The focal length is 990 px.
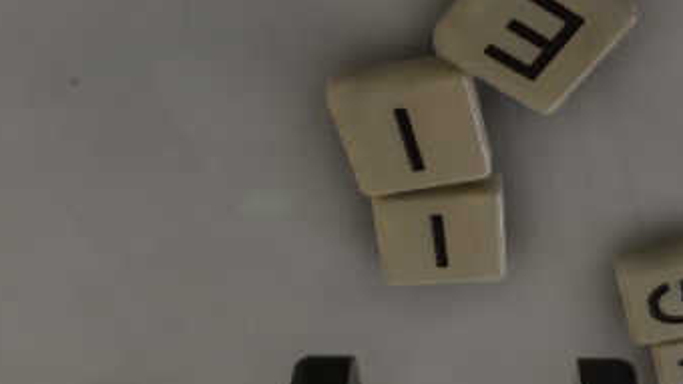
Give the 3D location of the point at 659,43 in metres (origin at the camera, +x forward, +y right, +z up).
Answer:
(0.129, 0.042, 0.020)

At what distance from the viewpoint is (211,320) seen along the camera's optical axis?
0.569 feet

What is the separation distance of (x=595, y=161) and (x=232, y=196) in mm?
55

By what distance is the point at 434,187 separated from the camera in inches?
5.66

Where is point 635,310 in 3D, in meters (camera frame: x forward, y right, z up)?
(0.155, 0.048, -0.019)

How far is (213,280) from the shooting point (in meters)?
0.167

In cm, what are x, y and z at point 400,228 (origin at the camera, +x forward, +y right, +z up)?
(14.8, 0.9, -0.5)

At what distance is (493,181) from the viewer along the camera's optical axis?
0.143m

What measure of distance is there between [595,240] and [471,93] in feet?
0.124

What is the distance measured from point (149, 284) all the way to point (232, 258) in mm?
15

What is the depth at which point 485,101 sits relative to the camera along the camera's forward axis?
138 mm

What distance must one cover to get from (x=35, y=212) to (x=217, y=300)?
3.1cm

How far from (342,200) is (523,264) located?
0.103 feet

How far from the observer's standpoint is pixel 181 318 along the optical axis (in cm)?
17.4

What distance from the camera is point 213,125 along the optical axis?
0.145 metres

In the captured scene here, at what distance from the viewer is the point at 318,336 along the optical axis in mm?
174

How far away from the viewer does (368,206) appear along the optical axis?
153 mm
